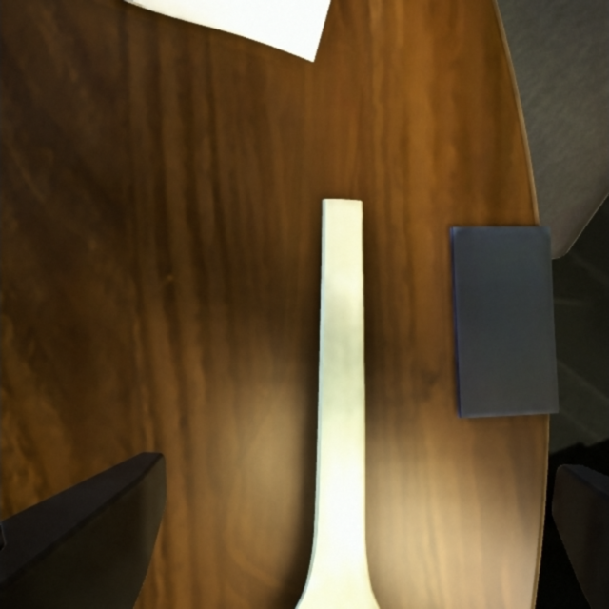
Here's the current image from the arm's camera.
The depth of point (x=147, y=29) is 148 mm.
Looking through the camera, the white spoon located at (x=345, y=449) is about 138 mm away.
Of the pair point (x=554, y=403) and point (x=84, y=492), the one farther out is point (x=554, y=403).
